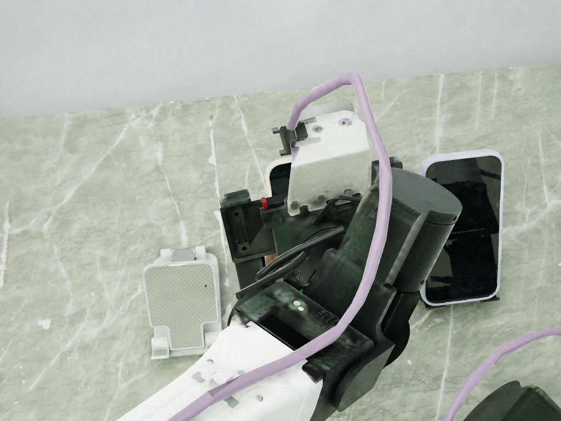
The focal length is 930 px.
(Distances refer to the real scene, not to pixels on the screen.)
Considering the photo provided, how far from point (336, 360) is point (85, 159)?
582 millimetres

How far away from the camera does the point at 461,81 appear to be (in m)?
1.082

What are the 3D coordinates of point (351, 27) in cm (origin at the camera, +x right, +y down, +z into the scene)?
(7.8, -20.2, 102.7)

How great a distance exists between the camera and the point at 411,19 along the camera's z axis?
1028 mm

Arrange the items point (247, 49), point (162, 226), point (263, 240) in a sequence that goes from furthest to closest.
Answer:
point (247, 49), point (162, 226), point (263, 240)

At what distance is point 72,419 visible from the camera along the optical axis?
853 millimetres

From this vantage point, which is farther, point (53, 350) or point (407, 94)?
point (407, 94)

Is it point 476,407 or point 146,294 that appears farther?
point 146,294

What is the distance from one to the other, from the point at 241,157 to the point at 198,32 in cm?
14.3

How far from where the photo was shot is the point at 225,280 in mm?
934

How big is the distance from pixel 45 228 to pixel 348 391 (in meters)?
0.531

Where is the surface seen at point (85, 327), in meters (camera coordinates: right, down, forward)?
(-0.190, 0.114, 0.906)

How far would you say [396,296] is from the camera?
1.891ft

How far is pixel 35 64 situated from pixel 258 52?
0.802 ft

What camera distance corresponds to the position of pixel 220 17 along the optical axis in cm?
99.1

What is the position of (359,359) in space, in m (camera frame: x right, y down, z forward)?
(0.045, 0.086, 0.537)

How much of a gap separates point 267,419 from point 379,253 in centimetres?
11.6

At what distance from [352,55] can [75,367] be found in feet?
1.520

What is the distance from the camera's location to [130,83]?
1057 millimetres

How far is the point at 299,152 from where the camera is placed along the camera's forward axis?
2.087 ft

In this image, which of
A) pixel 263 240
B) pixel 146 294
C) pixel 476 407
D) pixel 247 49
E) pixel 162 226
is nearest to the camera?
pixel 476 407

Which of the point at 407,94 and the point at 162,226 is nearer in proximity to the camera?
the point at 162,226

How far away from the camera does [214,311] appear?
858 millimetres
